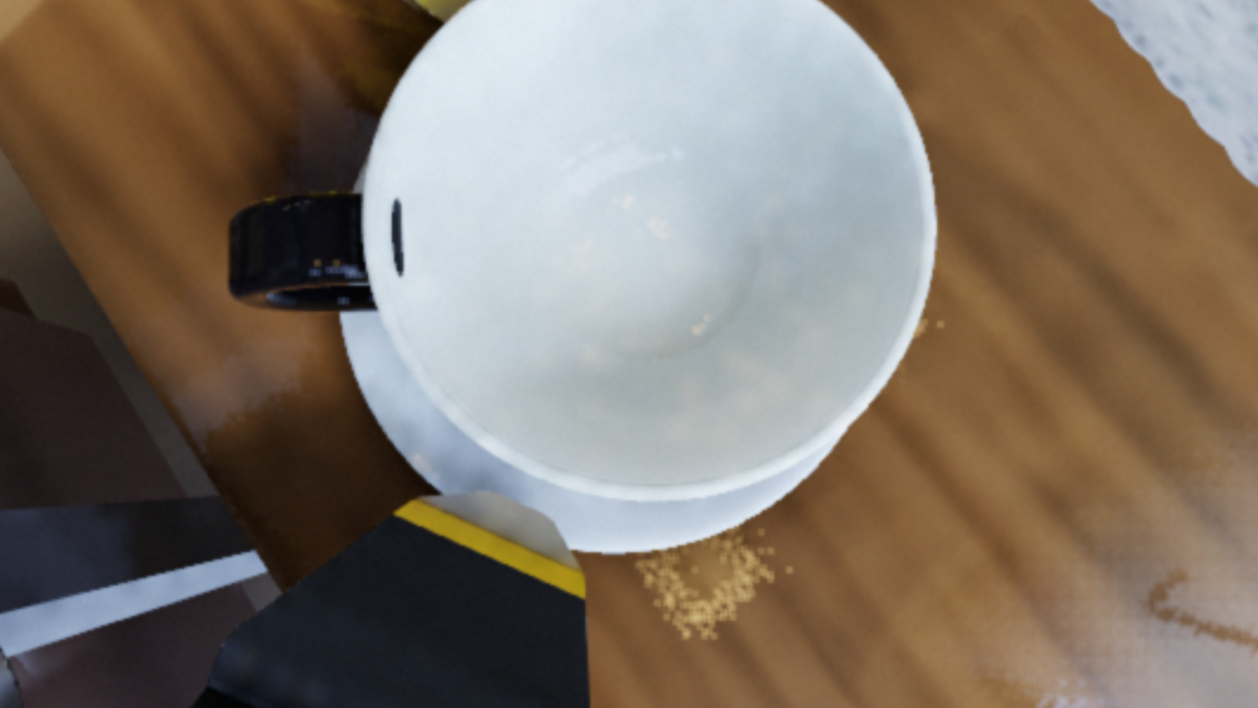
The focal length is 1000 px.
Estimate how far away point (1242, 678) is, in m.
0.242
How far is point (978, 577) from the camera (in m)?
0.241
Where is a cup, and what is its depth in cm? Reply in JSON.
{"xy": [711, 149], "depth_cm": 23.8}
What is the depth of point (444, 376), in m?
0.181
